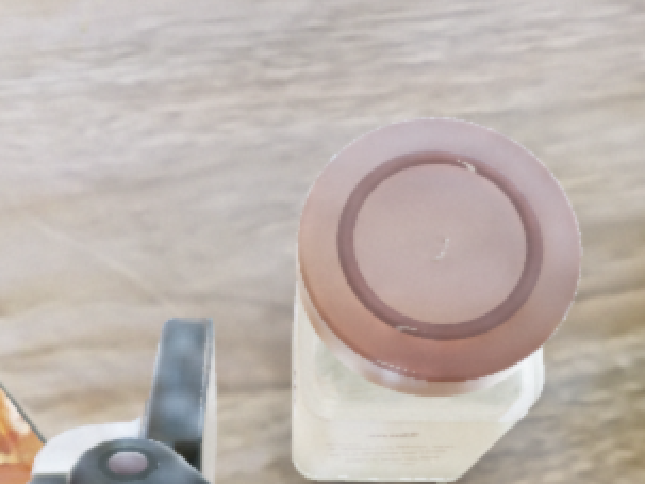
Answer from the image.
more distant of the point at column 205, row 325 / the point at column 358, row 122: point at column 358, row 122
the point at column 209, row 137 camera range (cm): 30.4
the point at column 560, row 229 depth estimate (cm): 18.4
line length the point at column 382, row 39 to the point at column 490, row 367 (cm): 16.0
the point at column 382, row 39 depth (cm): 31.6
the point at column 614, row 299 camera depth (cm): 29.3
depth of the point at column 490, row 367 (cm): 17.5
line length the point at column 614, row 299 to the point at column 560, row 229 (cm): 11.6
